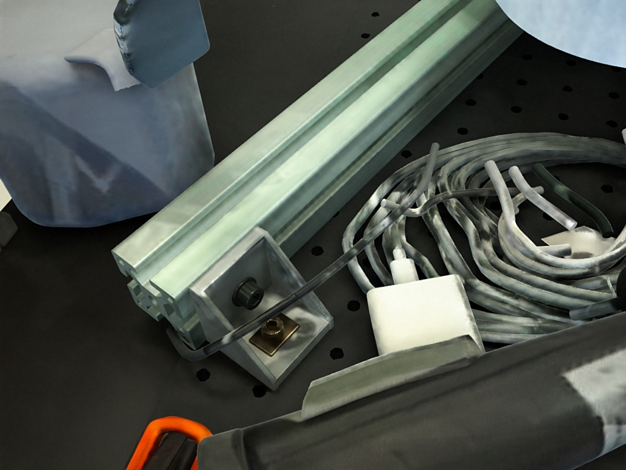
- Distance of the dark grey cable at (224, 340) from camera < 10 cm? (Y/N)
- N
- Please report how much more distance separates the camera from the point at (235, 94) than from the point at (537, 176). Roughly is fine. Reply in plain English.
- 8 cm behind.
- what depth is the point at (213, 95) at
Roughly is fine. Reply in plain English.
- It's 42 cm away.
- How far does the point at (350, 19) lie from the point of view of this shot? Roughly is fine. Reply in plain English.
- Its depth is about 46 cm.
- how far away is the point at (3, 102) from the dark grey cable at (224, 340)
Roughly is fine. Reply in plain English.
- I'd say 14 cm.
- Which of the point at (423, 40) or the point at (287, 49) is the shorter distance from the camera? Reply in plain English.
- It's the point at (423, 40).
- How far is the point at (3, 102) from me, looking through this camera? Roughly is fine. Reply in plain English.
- It's about 28 cm away.
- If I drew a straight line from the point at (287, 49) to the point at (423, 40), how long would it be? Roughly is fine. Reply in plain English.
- Estimated: 11 cm.
